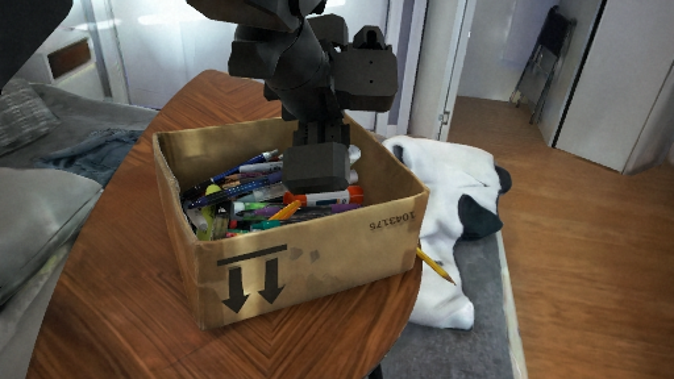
How far is the blue pen at pixel (x=254, y=184) from the brown box at pixel (x=342, y=246)? [cm] 14.5 cm
How much is the distance from pixel (x=165, y=298) to pixel (x=312, y=336)? [cm] 15.1 cm
From the camera's point of view, is pixel (x=469, y=242) or pixel (x=186, y=367) farther away? Pixel (x=469, y=242)
Estimate how far from the lens the blue pen at pixel (x=254, y=184) is. [cm] 53.6 cm
Work out how far the brown box at pixel (x=342, y=246) is from the camera's viewpoint. [cm] 44.7 cm
Depth to pixel (x=312, y=336), please. [cm] 44.3 cm
Estimate the distance that separates pixel (x=215, y=261) and pixel (x=363, y=225). [cm] 13.8 cm
